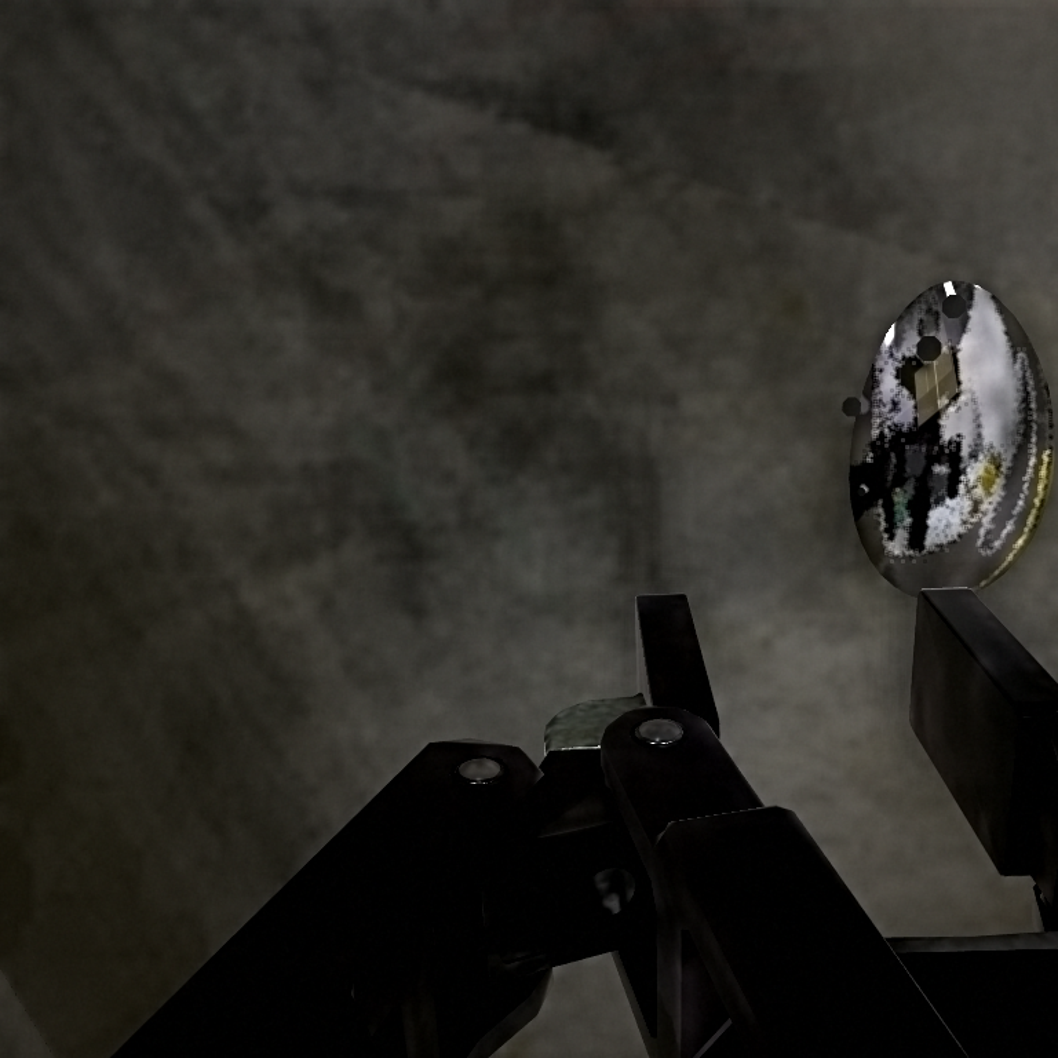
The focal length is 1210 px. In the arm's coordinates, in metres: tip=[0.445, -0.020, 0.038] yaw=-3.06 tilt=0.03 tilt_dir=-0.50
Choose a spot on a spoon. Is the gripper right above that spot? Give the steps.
Spoon: pixel (985, 438)
Going straight down, the gripper lands at: (771, 597)
Offset right in the image ≈ 0.029 m
Offset up in the image ≈ 0.025 m
Image right, in the arm's axes = (cos(yaw), sin(yaw)) = (cos(-3.06), sin(-3.06)) = (-0.997, -0.082)
Image up, in the arm's axes = (-sin(yaw), cos(yaw)) = (0.082, -0.997)
Move = offset right × image right + offset up × image up = 0.029 × (-0.997, -0.082) + 0.025 × (0.082, -0.997) = (-0.027, -0.027) m
Goal = tip + move = (0.445, -0.020) + (-0.027, -0.027) = (0.418, -0.047) m
Distance to move = √((-0.027)² + (-0.027)²) = 0.038 m
Lined up (within 0.02 m)? 0.038 ≥ 0.02, so no
